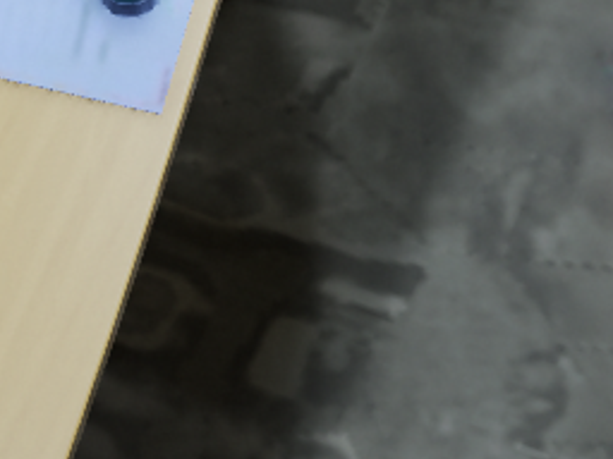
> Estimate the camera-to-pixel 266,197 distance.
approximately 3.37 m
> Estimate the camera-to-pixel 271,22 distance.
approximately 3.44 m
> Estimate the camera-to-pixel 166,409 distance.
approximately 3.28 m
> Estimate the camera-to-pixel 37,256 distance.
approximately 2.45 m
